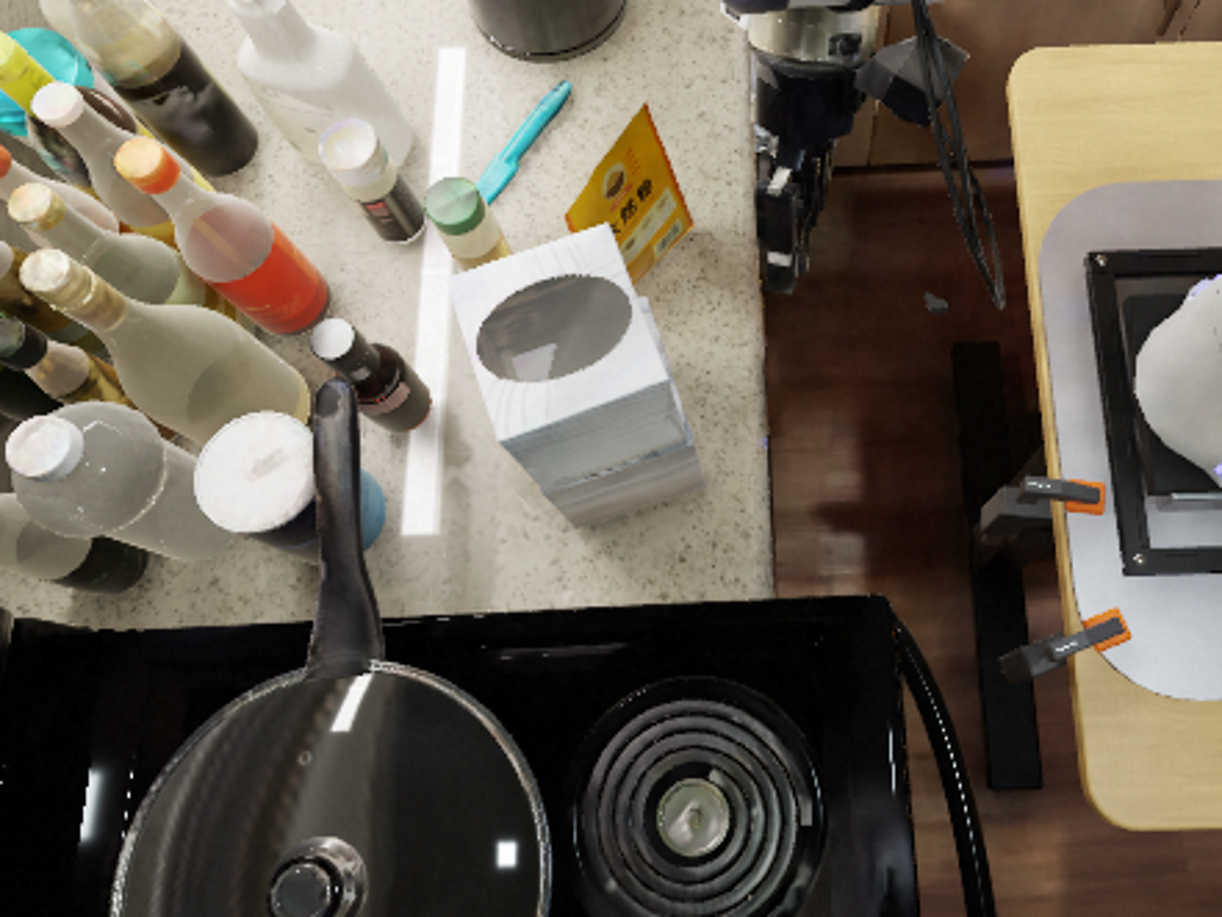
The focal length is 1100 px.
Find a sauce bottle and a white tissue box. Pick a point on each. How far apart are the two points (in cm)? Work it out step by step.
Sauce bottle: at (225, 256), depth: about 80.2 cm
White tissue box: at (555, 347), depth: about 65.9 cm
Difference across the image: about 27.7 cm
Depth difference = 80.2 - 65.9 = 14.3 cm
Distance = sqrt(difference across the image^2 + depth difference^2) = sqrt(27.7^2 + 14.3^2) = 31.2 cm
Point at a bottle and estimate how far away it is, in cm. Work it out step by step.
Pixel: (178, 87)
Edges: (133, 109), (193, 48)
Span in the image = sqrt((193 - 133)^2 + (109 - 48)^2) = 86 px
Physical span: about 6.8 cm
Depth = focal length * physical span / span in the image = 1100 * 6.8 / 86 = 87.0 cm
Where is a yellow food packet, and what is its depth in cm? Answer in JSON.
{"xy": [635, 203], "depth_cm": 87.4}
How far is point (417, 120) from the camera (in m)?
1.006
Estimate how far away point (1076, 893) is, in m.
1.572
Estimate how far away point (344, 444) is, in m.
0.746
